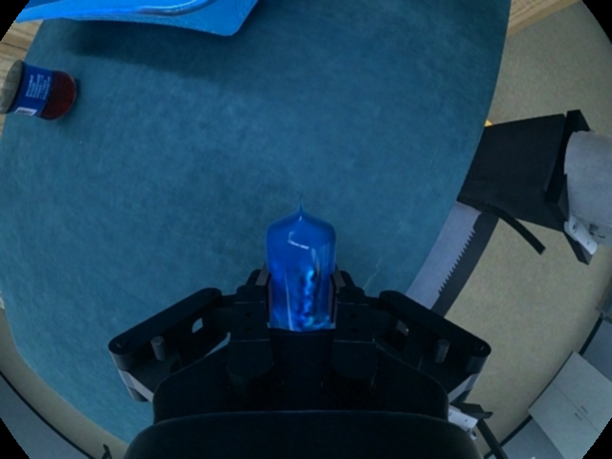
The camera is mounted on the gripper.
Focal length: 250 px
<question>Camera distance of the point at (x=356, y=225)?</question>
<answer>0.223 m</answer>
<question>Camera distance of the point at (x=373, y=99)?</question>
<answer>0.198 m</answer>
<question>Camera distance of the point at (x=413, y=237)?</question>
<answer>0.227 m</answer>
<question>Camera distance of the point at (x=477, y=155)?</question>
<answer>0.398 m</answer>
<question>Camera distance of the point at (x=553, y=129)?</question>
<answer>0.216 m</answer>
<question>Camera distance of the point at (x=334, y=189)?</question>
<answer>0.216 m</answer>
